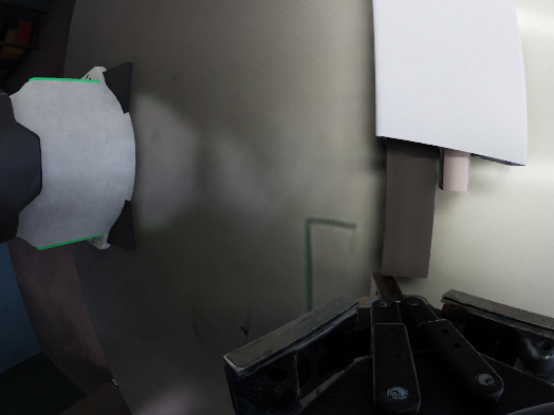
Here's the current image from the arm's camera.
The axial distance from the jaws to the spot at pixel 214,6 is 4cm.
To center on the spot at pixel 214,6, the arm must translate left.
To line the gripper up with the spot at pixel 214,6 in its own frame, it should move 11cm to the left and 19cm up.
